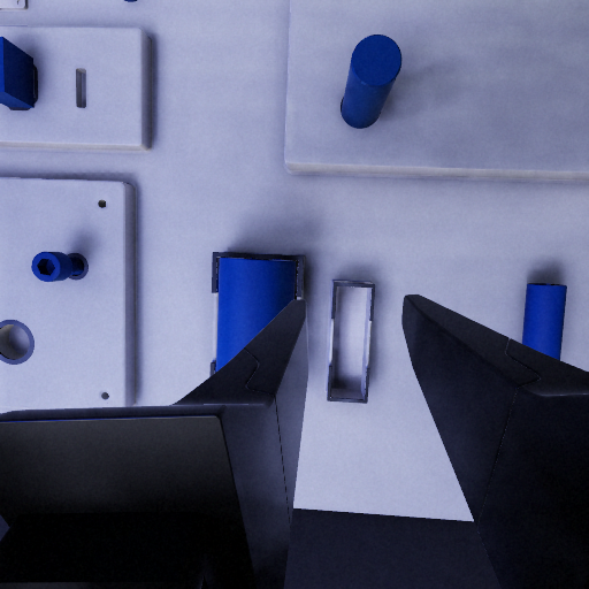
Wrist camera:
**How far into the scene is the blue small bolt at (43, 270), counting from the camera, in cm? Format: JSON**
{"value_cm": 15.3}

**Tell me the distance from the camera to point (228, 6). (Unit: cm) Format: JSON**
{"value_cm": 16.3}

**Roughly how far is the blue small bolt at (43, 270) from point (290, 148) in the actual scene, in cm? Format: JSON**
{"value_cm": 11.6}

**Point (290, 148) and point (449, 481): which is further from the camera? Format: JSON**
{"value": "point (449, 481)"}

